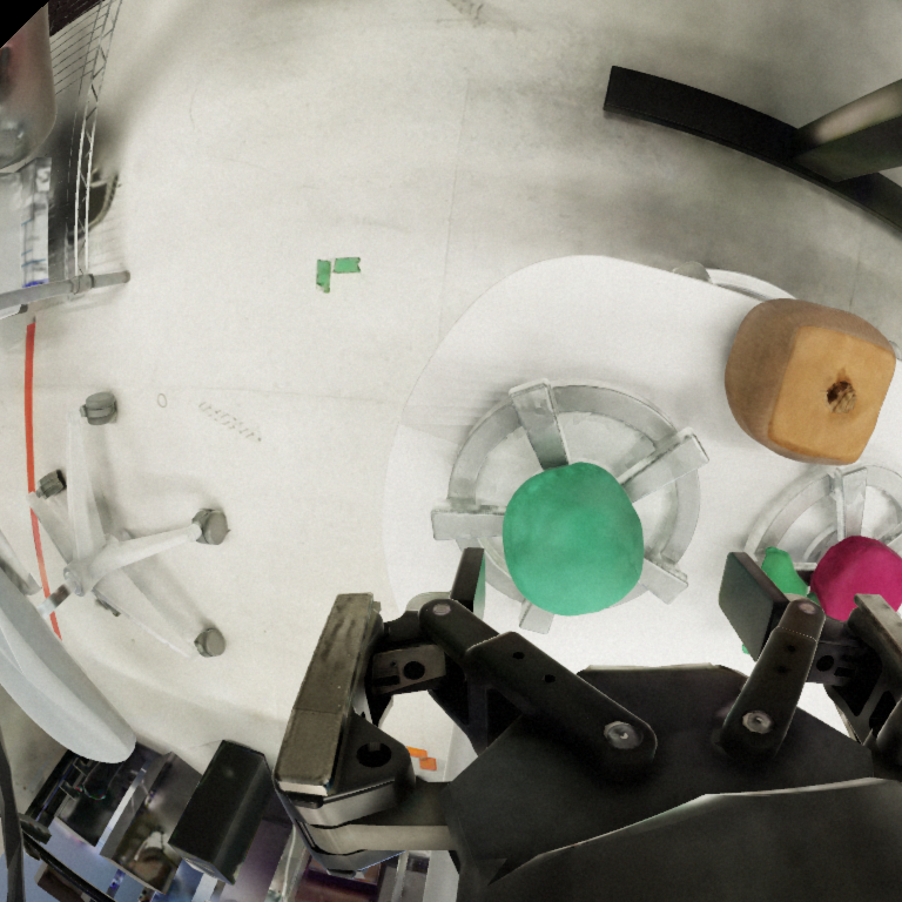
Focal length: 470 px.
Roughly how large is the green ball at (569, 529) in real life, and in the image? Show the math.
Real size ~ 6.5 cm
Edge pixels: (555, 467), (590, 615)
Size in the image = sqrt((590 - 555)**2 + (615 - 467)**2) = 152 px
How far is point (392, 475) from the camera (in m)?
0.25
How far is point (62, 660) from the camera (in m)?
0.46
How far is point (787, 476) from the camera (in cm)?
22.7
